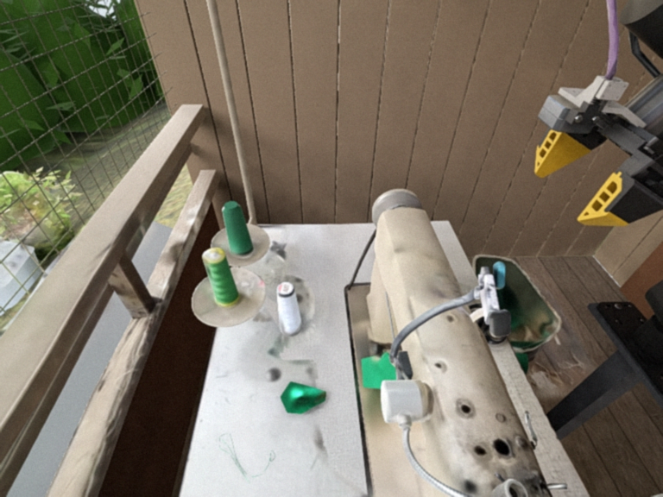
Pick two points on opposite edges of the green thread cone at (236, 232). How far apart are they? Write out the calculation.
Physical size ~ 11.5 cm
Edge pixels: (227, 201), (244, 256)
Size in the image = sqrt((244 - 227)**2 + (256 - 201)**2) = 58 px
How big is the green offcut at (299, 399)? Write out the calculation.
Physical size ~ 6.2 cm
Edge pixels: (281, 395), (318, 404)
Size in the image = sqrt((318 - 281)**2 + (404 - 395)**2) = 38 px
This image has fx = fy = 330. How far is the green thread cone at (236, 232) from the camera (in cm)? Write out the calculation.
Distance = focal length * physical size / size in the image = 330 * 11.5 / 58 = 65.4 cm
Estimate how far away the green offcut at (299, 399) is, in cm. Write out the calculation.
Distance = focal length * physical size / size in the image = 330 * 6.2 / 38 = 53.8 cm
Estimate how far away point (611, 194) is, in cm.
33.6
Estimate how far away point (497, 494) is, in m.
0.251
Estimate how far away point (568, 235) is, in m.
1.741
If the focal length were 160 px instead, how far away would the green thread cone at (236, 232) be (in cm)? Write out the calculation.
Distance = focal length * physical size / size in the image = 160 * 11.5 / 58 = 31.7 cm
